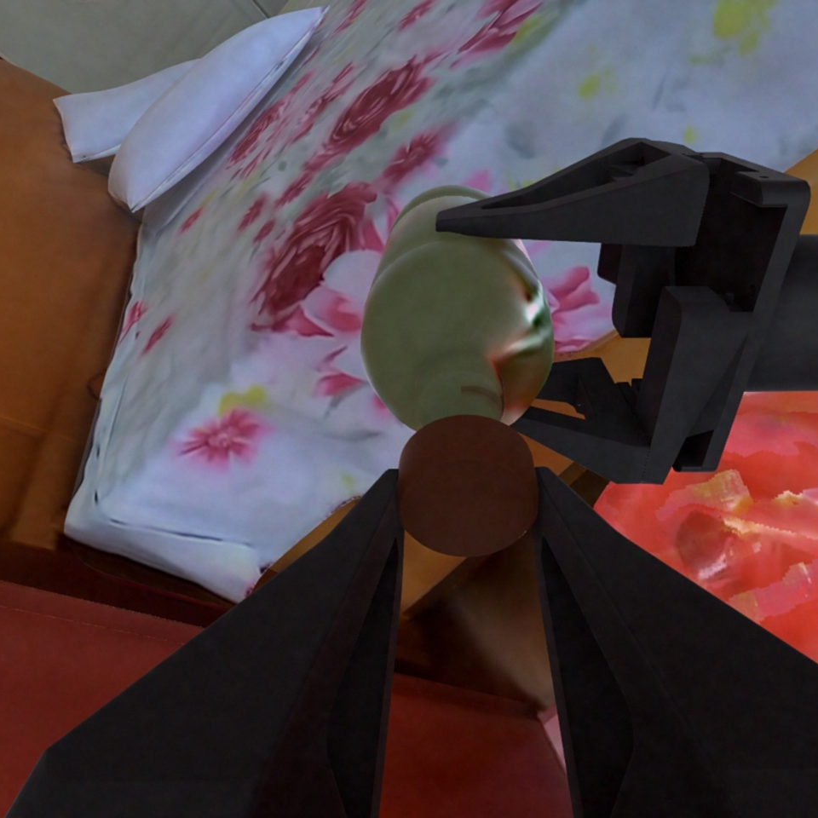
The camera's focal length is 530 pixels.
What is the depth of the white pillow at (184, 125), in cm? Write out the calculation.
Actual size ≈ 44.4 cm
Edge pixels: (113, 196), (300, 10)
Size in pixels = √((300 - 113)² + (196 - 10)²) = 264 px
Distance = focal length × actual size / size in pixels = 530 × 44.4 / 264 = 89.1 cm
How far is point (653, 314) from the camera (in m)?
0.209
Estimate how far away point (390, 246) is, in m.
0.189
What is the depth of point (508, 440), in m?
0.106
